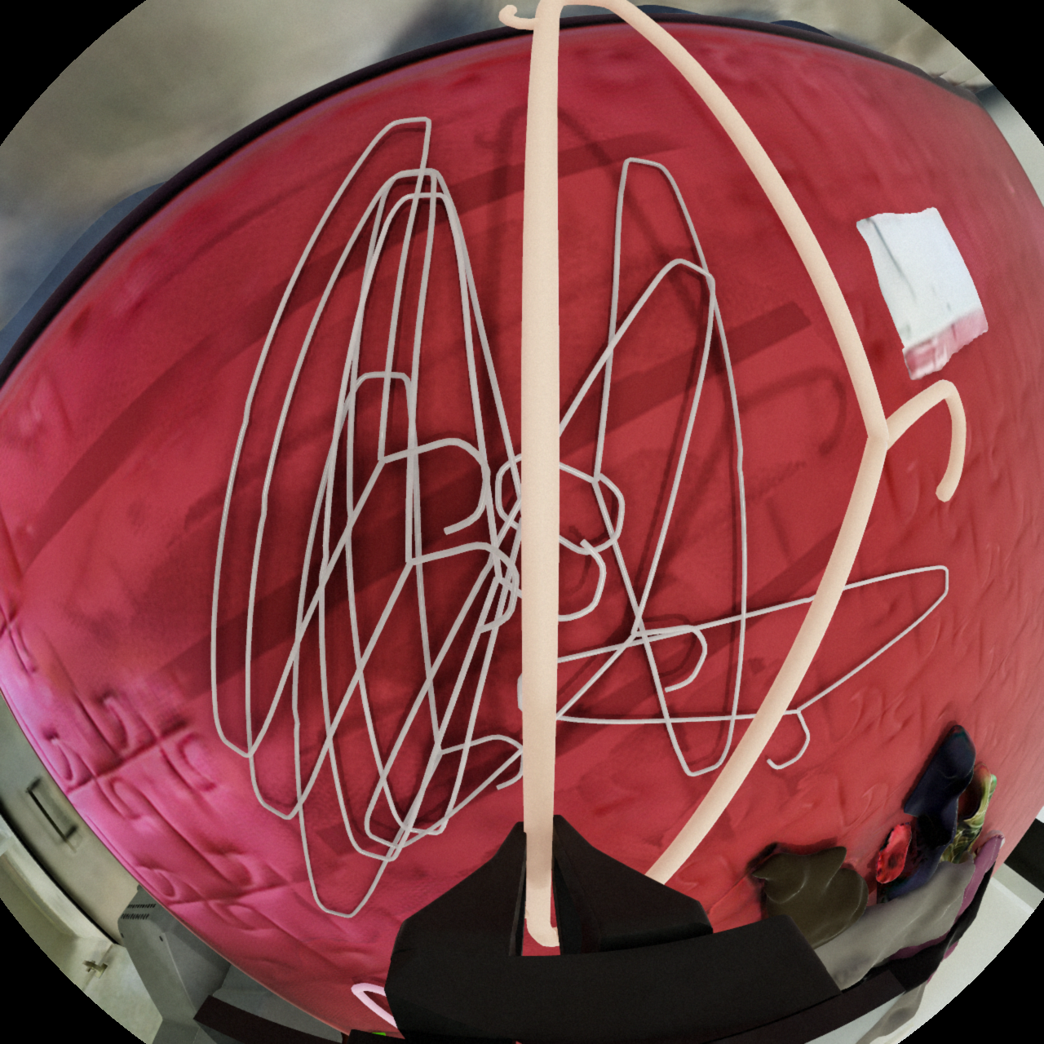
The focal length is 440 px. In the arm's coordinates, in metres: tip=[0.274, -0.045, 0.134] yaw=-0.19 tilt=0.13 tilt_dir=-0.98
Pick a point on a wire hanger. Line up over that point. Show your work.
Wire hanger: pixel (468, 447)
Where the gripper would land: (513, 694)
Gap right in the image ≈ -0.020 m
Gap up in the image ≈ 0.126 m
Image right, in the arm's axes = (cos(yaw), sin(yaw)) = (cos(-0.19), sin(-0.19)) = (0.982, -0.189)
Image up, in the arm's axes = (-sin(yaw), cos(yaw)) = (0.189, 0.982)
Move = gap right · image right + gap up · image up = -0.020 · (0.982, -0.189) + 0.126 · (0.189, 0.982) = (0.004, 0.128) m
Target = tip + move = (0.274, -0.045) + (0.004, 0.128) = (0.278, 0.083) m
Length of the move = √(0.004² + 0.128²) = 0.128 m
Already lined up (within 0.02 m)? 0.128 ≥ 0.02, so no
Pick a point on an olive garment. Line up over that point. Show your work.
Olive garment: pixel (829, 891)
Where the gripper would land: (513, 694)
Gap right in the image ≈ 0.308 m
Gap up in the image ≈ -0.276 m
Image right, in the arm's axes = (cos(yaw), sin(yaw)) = (cos(-0.19), sin(-0.19)) = (0.982, -0.189)
Image up, in the arm's axes = (-sin(yaw), cos(yaw)) = (0.189, 0.982)
Move = gap right · image right + gap up · image up = 0.308 · (0.982, -0.189) + (-0.276) · (0.189, 0.982) = (0.250, -0.329) m
Target = tip + move = (0.274, -0.045) + (0.250, -0.329) = (0.524, -0.374) m
Length of the move = √(0.250² + (-0.329)²) = 0.413 m
Already lined up (within 0.02 m)? 0.413 ≥ 0.02, so no
